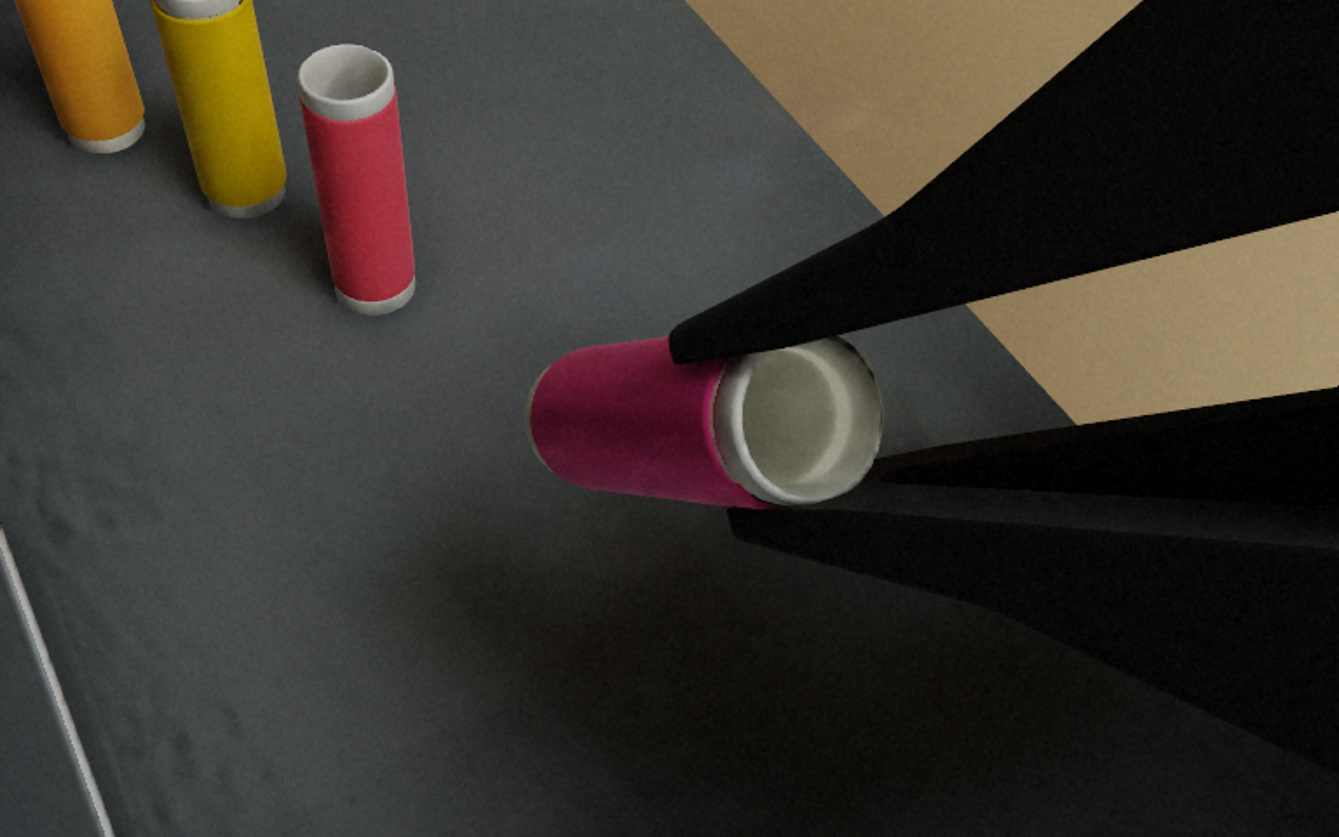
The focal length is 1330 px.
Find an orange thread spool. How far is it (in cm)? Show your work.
Pixel: (88, 53)
Edges: (45, 82), (128, 54)
Span in pixels = √((128 - 45)² + (82 - 54)²) = 88 px
True span ≈ 1.8 cm
Depth = focal length × true span / span in pixels = 1330 × 1.8 / 88 = 27.2 cm
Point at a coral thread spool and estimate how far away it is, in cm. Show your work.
Pixel: (356, 171)
Edges: (315, 187), (404, 172)
Span in pixels = √((404 - 315)² + (187 - 172)²) = 90 px
True span ≈ 1.7 cm
Depth = focal length × true span / span in pixels = 1330 × 1.7 / 90 = 25.1 cm
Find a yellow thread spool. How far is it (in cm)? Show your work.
Pixel: (237, 95)
Edges: (181, 113), (269, 95)
Span in pixels = √((269 - 181)² + (113 - 95)²) = 90 px
True span ≈ 1.8 cm
Depth = focal length × true span / span in pixels = 1330 × 1.8 / 90 = 26.6 cm
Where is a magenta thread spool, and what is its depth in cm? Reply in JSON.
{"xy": [654, 415], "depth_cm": 13.5}
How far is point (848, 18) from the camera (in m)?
1.575
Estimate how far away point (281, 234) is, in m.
0.293
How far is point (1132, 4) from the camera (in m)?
1.637
